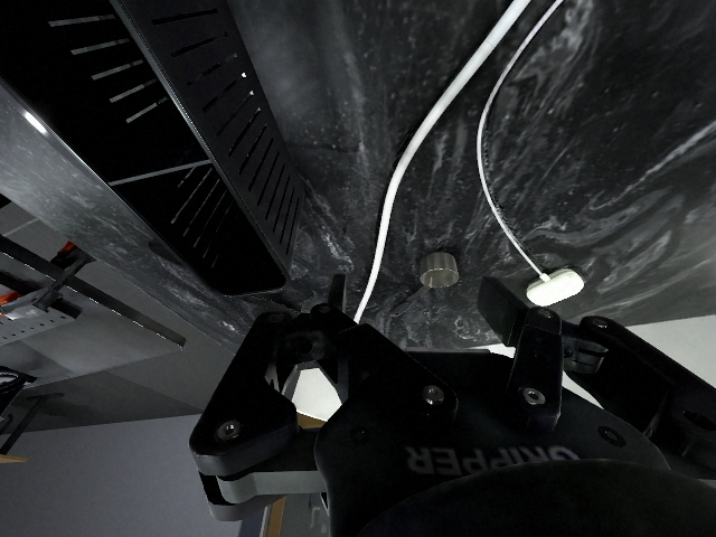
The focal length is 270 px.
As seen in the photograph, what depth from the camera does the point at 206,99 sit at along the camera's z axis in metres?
0.123

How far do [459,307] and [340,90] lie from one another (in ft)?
1.030

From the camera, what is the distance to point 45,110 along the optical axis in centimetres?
10.9

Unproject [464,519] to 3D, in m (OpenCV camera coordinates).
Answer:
(0.013, 0.031, 0.033)

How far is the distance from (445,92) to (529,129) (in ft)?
0.260

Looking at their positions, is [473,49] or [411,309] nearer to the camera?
[473,49]

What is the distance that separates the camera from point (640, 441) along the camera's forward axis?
0.212ft

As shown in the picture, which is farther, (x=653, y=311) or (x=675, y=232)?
(x=653, y=311)

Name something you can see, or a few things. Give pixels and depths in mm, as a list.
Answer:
- black utensil holder (247, 149): 155 mm
- thin white charger cable (490, 100): 197 mm
- thick white power cord (491, 38): 166 mm

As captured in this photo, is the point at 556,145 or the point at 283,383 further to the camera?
the point at 556,145

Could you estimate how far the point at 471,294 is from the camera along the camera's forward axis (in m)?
0.371

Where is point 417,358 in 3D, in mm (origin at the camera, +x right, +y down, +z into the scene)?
(20, 30, 90)

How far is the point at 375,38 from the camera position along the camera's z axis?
0.575ft

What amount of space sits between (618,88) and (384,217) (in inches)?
7.62

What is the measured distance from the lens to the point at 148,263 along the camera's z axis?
1.087 feet

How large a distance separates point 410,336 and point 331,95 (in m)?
0.368

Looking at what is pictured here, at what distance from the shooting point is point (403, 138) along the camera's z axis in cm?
22.0

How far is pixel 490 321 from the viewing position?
5.66 inches
